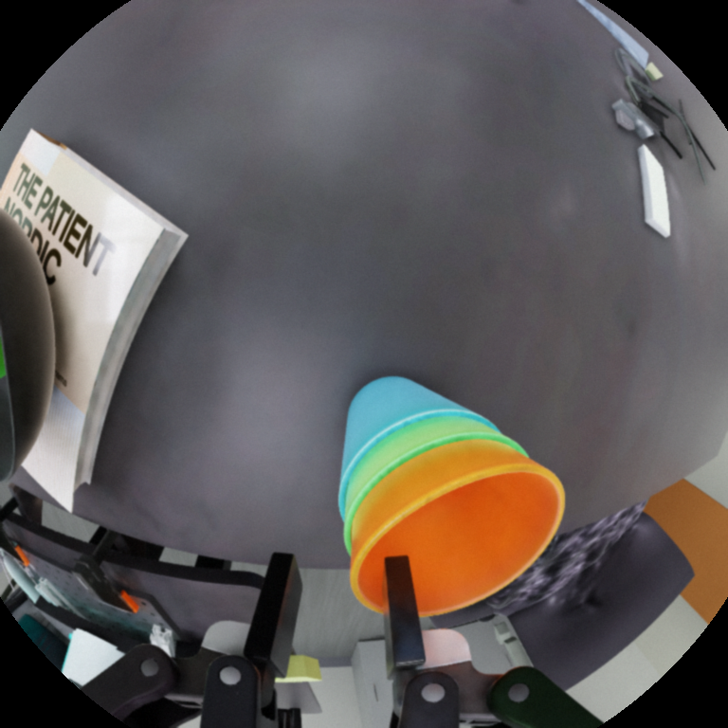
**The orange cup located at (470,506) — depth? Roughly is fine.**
13 centimetres

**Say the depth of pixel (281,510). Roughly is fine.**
21 centimetres

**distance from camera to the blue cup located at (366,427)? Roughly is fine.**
12 centimetres

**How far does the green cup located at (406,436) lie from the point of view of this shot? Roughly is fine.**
10 centimetres

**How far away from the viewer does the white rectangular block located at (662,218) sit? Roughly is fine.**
18 centimetres

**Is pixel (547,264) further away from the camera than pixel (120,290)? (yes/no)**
yes

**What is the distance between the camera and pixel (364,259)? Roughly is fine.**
17 centimetres

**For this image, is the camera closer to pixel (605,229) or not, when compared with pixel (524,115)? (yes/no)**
no

